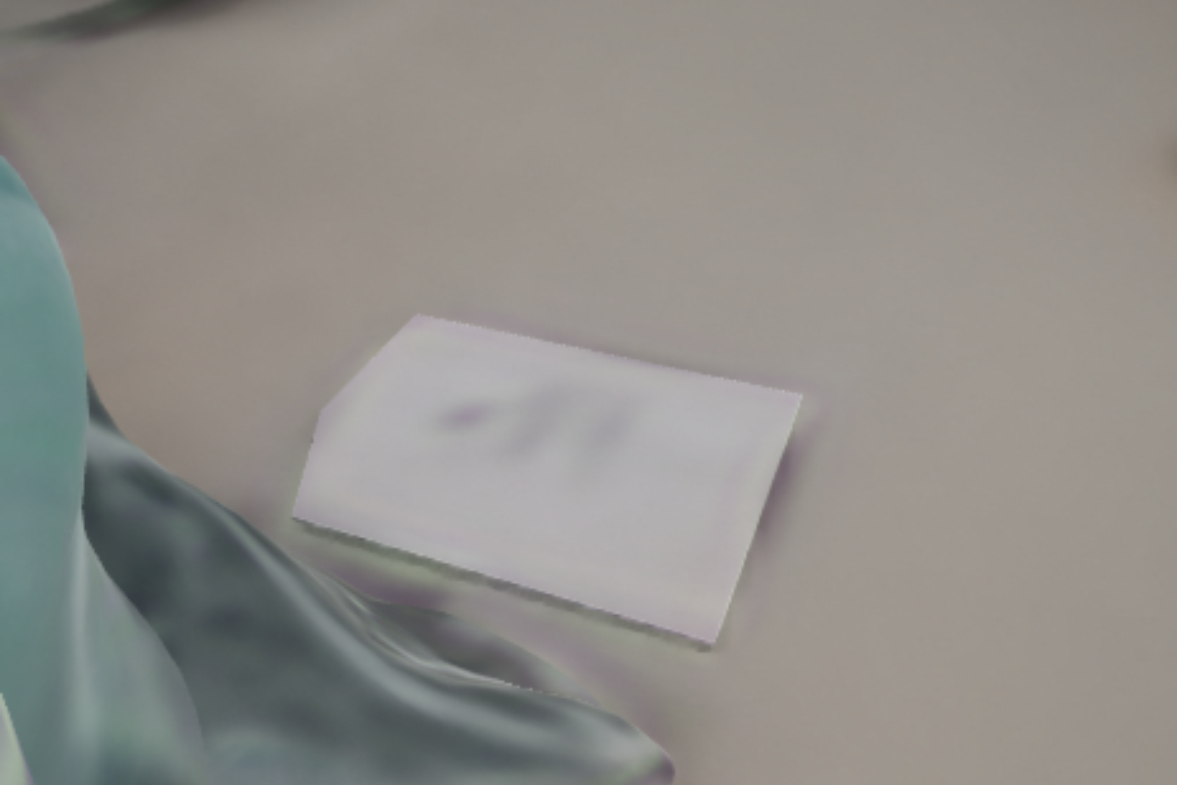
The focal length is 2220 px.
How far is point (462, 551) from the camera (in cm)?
31.4
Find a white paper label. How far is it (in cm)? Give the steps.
Pixel: (549, 488)
Endpoints: (338, 395), (758, 521)
Span in the image = √((758 − 338)² + (521 − 395)²) = 438 px
Physical span ≈ 6.8 cm
Distance from the camera = focal length × physical span / span in the image = 2220 × 6.8 / 438 = 34.5 cm
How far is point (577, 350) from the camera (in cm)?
34.8
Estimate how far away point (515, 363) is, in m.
0.345
